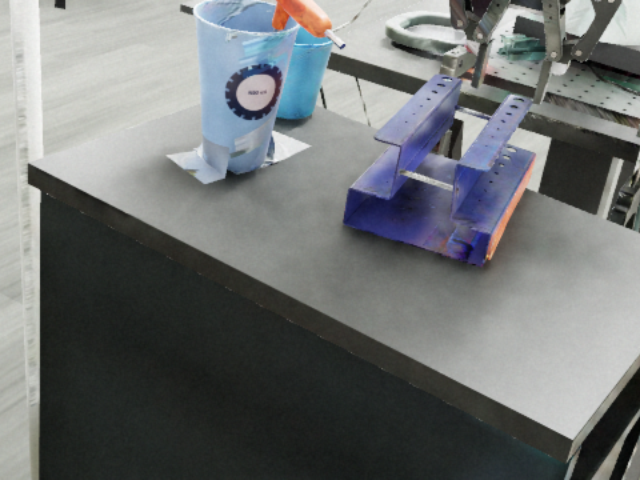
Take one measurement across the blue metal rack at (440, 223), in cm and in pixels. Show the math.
Actual span ≈ 12.5 cm
Edges: (388, 146), (523, 189)
Apparent span = √((523 - 388)² + (189 - 146)²) = 142 px
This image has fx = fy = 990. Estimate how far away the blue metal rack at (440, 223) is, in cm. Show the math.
Depth = focal length × actual span / apparent span = 990 × 12.5 / 142 = 87.1 cm
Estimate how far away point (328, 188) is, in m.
0.87
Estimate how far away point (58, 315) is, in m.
0.90
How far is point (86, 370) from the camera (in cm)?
89.7
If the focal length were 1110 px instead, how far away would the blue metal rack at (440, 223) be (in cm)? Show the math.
Depth = focal length × actual span / apparent span = 1110 × 12.5 / 142 = 97.7 cm
